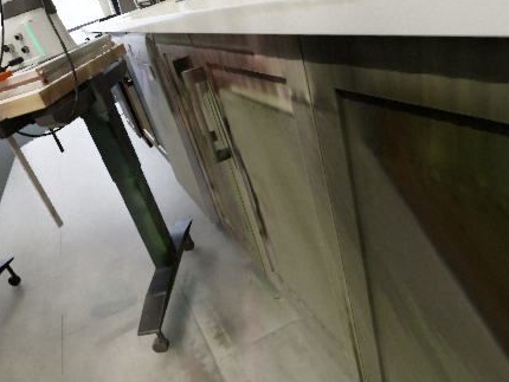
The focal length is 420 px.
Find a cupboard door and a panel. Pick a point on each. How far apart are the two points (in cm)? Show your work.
Cupboard door: pixel (298, 241), depth ≈ 88.5 cm
Panel: pixel (152, 71), depth ≈ 143.3 cm
Offset in the image plane ≈ 71.4 cm
Depth offset = 143.3 - 88.5 = 54.8 cm
Distance = √(offset in the image plane² + depth offset²) = √(71.4² + 54.8²) = 90.0 cm
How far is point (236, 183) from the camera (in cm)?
114.4
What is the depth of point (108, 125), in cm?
115.4
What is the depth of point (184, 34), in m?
0.972
